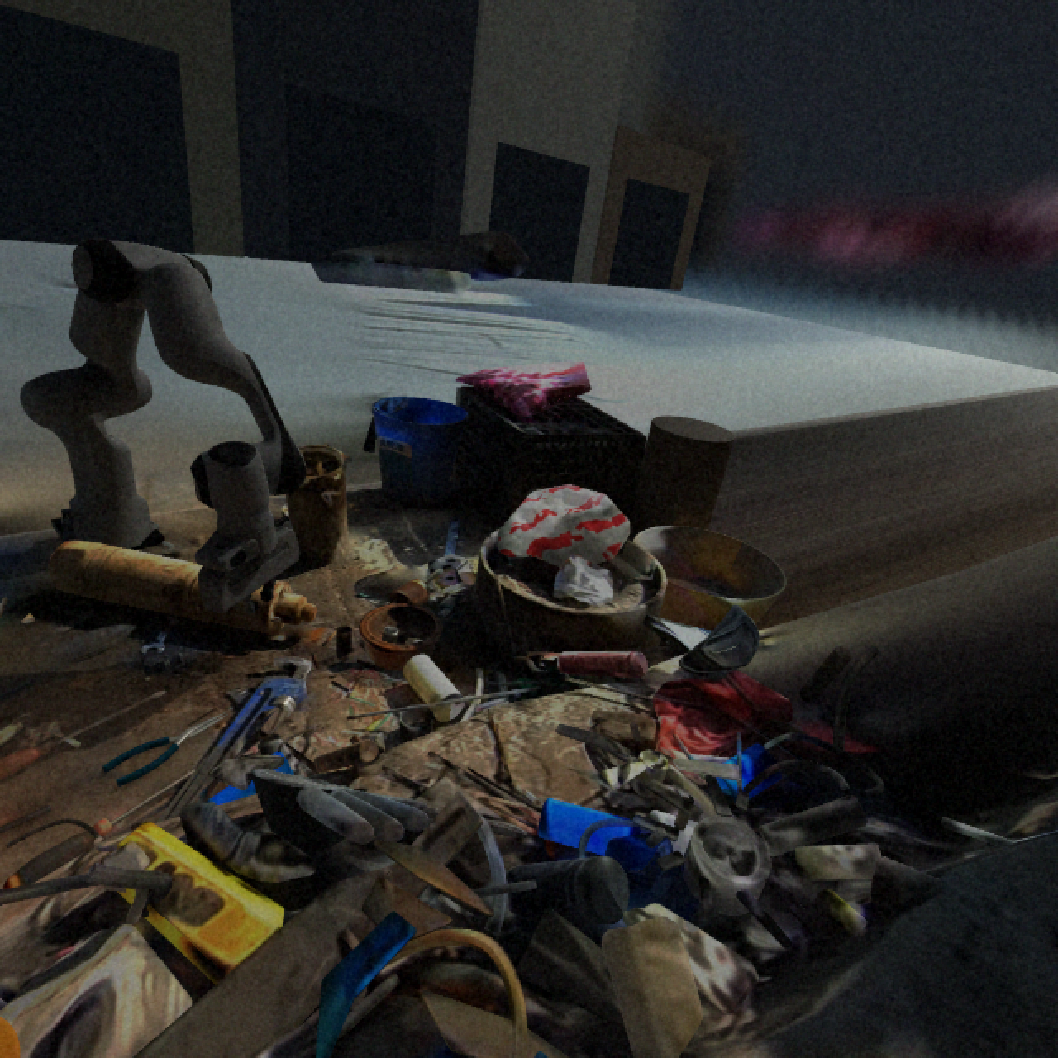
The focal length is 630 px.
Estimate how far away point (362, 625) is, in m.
1.194
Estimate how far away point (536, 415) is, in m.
1.824
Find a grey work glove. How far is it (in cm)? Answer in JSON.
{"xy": [336, 809], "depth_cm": 58.5}
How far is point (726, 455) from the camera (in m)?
1.755
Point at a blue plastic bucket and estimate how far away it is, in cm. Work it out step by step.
Location: (424, 463)
Edges: (365, 438), (455, 456)
Apparent size = √((455 - 365)² + (456 - 438)²) = 92 px
True size ≈ 28.1 cm
Distance = focal length × true size / apparent size = 630 × 28.1 / 92 = 192.4 cm
